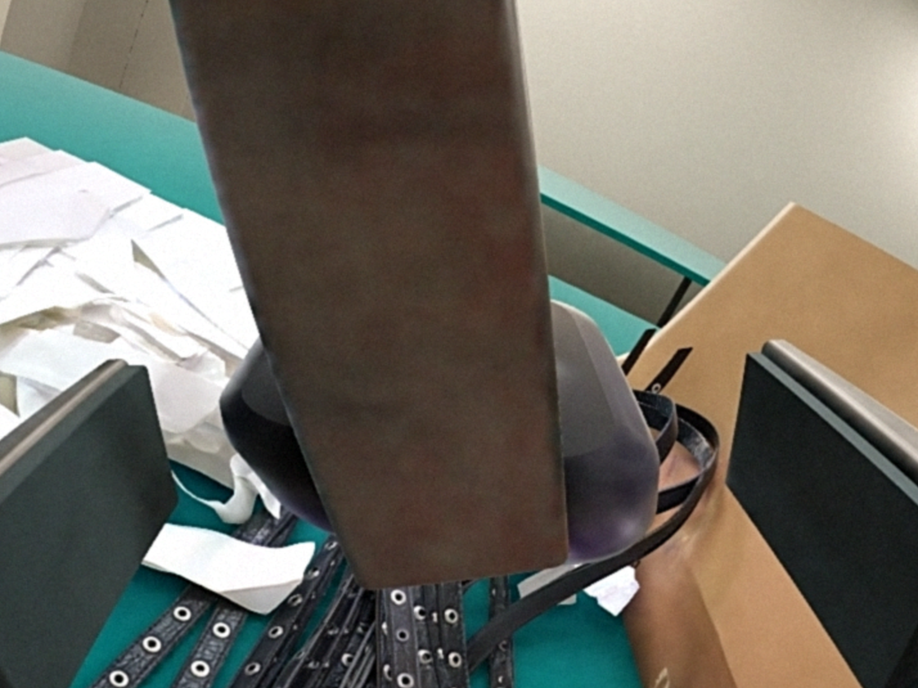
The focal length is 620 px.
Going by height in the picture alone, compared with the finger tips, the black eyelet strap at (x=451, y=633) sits lower.
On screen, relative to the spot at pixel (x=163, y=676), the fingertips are higher.
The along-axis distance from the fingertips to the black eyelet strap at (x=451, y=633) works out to 0.207 metres.
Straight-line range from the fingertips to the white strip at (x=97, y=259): 0.430 metres.
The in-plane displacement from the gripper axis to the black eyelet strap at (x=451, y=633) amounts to 0.002 metres left and 0.256 metres down.
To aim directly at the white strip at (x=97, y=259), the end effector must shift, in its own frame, down.
